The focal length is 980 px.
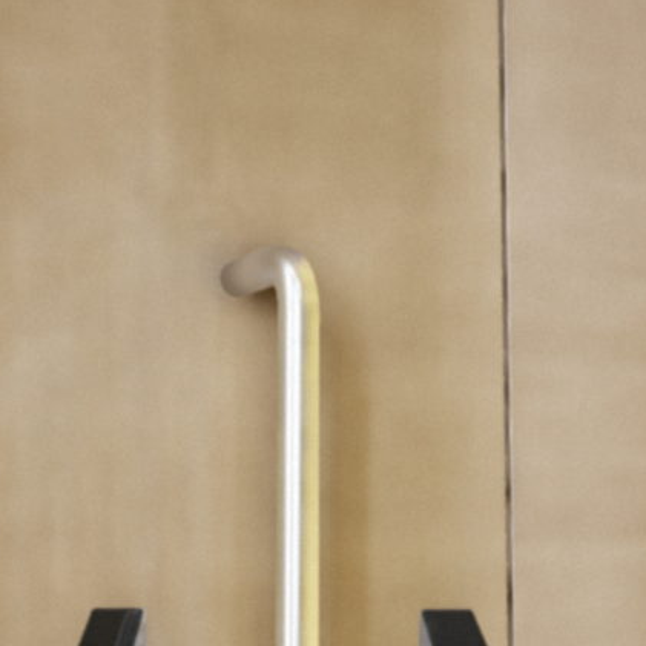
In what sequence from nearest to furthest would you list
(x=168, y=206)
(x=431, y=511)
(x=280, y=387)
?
1. (x=280, y=387)
2. (x=168, y=206)
3. (x=431, y=511)

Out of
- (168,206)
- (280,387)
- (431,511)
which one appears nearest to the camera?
(280,387)

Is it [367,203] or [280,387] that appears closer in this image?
[280,387]

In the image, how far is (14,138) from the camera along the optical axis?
0.640 ft

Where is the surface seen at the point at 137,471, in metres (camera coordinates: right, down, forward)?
(-0.038, 0.031, 0.199)

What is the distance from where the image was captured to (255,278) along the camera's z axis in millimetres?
200

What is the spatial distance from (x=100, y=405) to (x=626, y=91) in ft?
0.576

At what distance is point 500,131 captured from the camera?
261mm

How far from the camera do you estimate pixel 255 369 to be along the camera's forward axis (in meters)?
0.215

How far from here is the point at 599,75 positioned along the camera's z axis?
278mm

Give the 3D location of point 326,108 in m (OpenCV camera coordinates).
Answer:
(0.001, -0.050, 0.233)

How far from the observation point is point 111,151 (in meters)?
0.205

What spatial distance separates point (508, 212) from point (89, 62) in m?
0.112

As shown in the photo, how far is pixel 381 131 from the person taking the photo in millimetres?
240

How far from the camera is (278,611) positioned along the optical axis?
17.9 cm

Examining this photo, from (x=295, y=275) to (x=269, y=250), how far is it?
0.035 ft

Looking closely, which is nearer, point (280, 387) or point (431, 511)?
point (280, 387)

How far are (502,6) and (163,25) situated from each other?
0.319ft

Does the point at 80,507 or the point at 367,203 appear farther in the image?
the point at 367,203

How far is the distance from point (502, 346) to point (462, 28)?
0.081 metres

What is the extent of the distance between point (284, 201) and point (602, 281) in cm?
9.7

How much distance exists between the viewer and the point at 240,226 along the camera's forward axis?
21.8 centimetres

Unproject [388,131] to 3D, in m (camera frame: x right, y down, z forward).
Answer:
(0.016, -0.046, 0.241)
